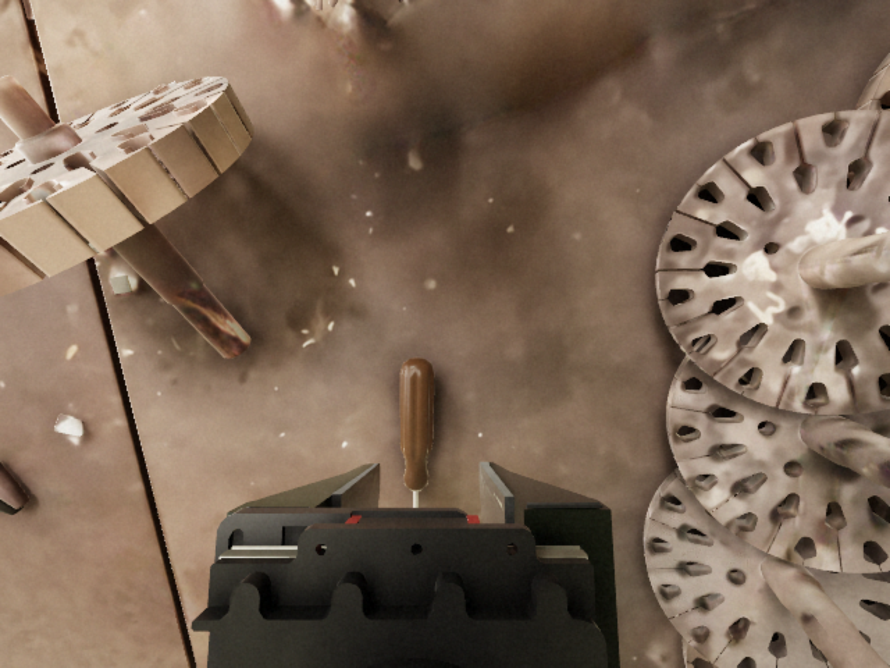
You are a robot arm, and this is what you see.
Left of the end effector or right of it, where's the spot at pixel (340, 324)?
left

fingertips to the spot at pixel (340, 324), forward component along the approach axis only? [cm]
3.2 cm

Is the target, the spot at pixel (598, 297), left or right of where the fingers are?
right

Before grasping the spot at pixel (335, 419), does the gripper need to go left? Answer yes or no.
yes

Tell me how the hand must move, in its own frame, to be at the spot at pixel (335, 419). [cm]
left by 5.5 cm, then up by 2.8 cm, then forward by 5.1 cm

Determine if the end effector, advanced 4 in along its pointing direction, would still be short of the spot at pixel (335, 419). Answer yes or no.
no

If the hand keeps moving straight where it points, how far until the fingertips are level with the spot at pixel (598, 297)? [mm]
26 mm

